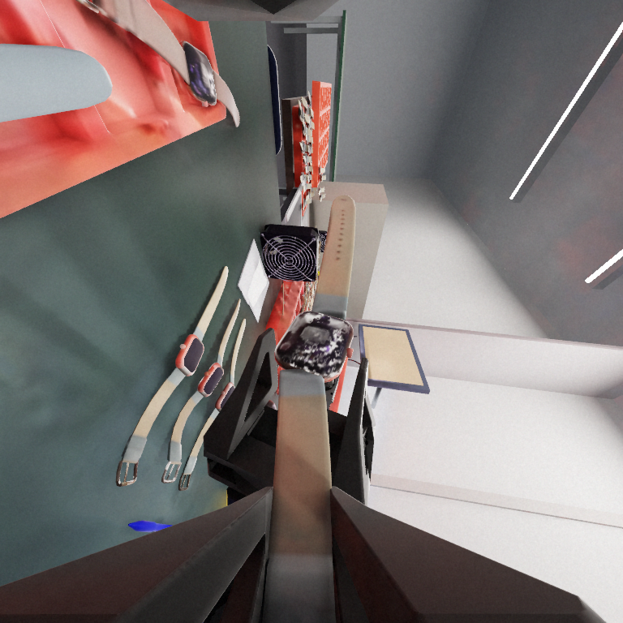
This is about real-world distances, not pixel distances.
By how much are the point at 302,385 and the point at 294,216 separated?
81.6 centimetres

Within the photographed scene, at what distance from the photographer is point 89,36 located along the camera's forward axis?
0.428 feet

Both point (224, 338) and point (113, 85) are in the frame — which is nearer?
point (113, 85)

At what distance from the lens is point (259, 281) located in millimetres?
501

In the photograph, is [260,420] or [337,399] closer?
[260,420]

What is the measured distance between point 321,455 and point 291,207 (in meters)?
0.764

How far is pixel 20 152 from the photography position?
0.342 ft

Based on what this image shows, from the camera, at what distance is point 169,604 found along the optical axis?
0.027m

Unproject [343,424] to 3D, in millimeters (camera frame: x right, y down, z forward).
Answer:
(25, 87, 177)

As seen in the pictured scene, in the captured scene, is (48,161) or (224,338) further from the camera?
(224,338)

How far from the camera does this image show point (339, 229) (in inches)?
6.86

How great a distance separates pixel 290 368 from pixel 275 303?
56.8 cm

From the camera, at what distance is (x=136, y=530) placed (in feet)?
0.725

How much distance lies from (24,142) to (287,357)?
160 millimetres

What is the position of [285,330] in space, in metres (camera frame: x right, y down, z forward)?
(-0.068, 0.049, 0.596)

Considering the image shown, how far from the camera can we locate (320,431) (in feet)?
0.300

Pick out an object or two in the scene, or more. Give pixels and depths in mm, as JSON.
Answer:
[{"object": "white paper sheet", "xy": [247, 268], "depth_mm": 434}, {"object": "pink watch", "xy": [176, 53], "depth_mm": 172}, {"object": "cream watch", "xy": [299, 556], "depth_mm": 70}]

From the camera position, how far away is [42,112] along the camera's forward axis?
10.1 cm
